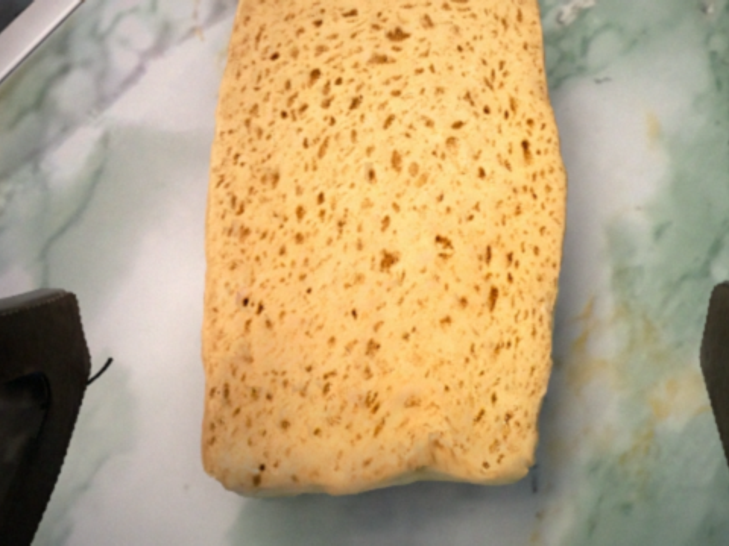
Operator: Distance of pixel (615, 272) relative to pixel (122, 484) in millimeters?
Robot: 119mm
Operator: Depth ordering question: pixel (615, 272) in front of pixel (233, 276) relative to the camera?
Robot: no
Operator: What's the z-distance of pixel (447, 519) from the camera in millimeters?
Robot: 160mm
